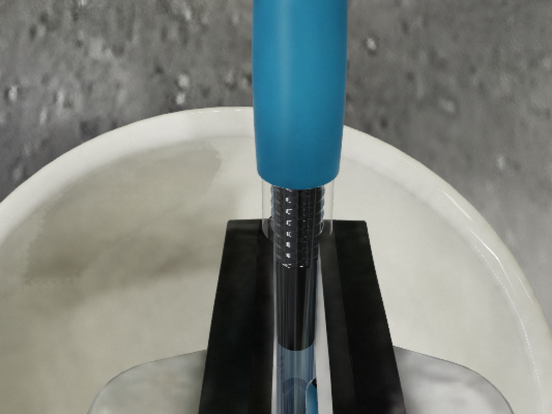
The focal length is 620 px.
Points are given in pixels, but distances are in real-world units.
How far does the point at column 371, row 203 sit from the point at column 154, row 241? 61mm.
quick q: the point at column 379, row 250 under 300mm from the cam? Yes.
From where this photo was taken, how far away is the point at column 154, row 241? 170mm.
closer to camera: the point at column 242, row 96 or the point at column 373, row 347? The point at column 373, row 347.
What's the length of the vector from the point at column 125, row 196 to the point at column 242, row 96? 56mm.
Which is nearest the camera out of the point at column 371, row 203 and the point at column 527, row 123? The point at column 371, row 203.
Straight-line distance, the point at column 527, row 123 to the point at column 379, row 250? 64mm.
